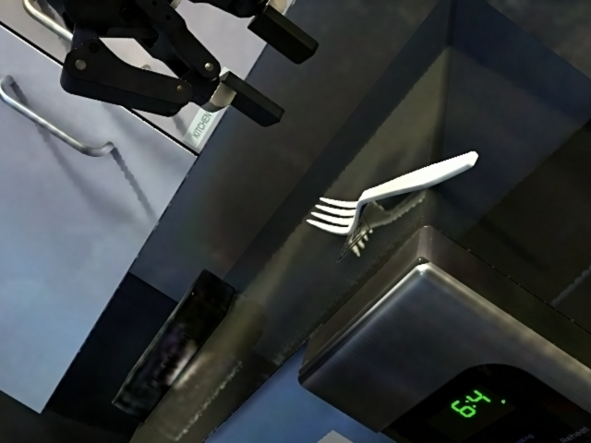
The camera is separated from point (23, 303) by 695 mm.
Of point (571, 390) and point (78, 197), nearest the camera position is point (571, 390).
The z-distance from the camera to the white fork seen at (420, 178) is 320 mm.
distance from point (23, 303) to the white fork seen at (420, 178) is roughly 535 mm
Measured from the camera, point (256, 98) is 322 mm away.
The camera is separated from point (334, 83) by 807 mm.
